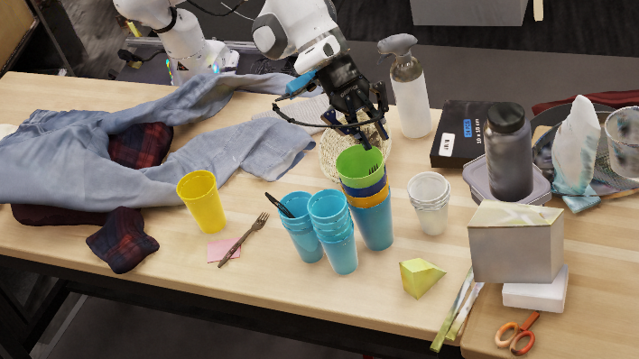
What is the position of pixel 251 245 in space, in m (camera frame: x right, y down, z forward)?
(-0.145, 0.142, 1.835)

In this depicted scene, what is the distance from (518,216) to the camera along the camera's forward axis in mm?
1468

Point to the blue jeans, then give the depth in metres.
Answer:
(87,175), 1.900 metres

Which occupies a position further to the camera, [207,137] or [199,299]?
[207,137]

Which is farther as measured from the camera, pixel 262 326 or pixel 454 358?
pixel 262 326

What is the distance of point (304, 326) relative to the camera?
1780 millimetres

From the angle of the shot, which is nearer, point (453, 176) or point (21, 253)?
point (453, 176)

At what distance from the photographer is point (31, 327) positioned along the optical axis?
8.751 feet

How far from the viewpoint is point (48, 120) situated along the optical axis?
2.09 metres

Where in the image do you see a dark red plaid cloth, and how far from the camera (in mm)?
(112, 247), 1881 mm

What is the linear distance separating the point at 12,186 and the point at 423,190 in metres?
0.90

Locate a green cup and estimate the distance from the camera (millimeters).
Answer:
(353, 161), 1662 millimeters

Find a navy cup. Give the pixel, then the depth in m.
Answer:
(370, 191), 1.606 m

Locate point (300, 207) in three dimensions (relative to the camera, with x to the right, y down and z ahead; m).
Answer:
(-0.037, 0.055, 1.727)

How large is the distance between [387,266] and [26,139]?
2.819 feet

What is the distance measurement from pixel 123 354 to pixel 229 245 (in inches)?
51.01

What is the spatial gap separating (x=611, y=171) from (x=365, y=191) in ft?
1.76

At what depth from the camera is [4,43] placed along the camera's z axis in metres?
3.07

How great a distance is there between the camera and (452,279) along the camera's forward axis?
166.3cm

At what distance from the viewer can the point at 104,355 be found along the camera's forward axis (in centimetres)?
296.9

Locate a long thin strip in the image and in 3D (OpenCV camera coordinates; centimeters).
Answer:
(451, 337), at (24.0, 28.7, 156.3)

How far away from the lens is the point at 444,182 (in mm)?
1693
